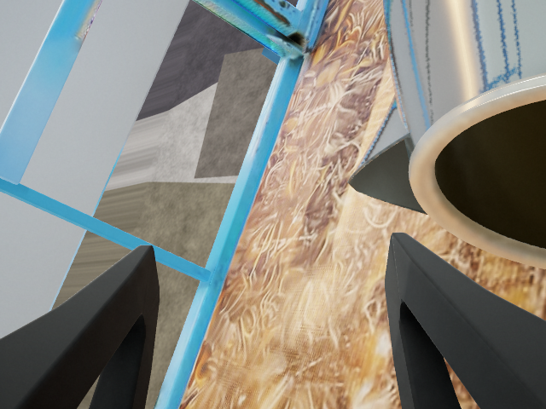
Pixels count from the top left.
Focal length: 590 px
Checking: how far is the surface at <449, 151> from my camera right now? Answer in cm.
18.8 centimetres.

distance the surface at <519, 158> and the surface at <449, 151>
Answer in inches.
1.4 inches.

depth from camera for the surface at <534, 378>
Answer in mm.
63 millimetres.

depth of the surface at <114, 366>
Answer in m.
0.110 metres.

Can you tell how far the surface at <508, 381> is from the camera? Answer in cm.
6.6 centimetres.

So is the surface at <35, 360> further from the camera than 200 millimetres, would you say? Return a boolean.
False

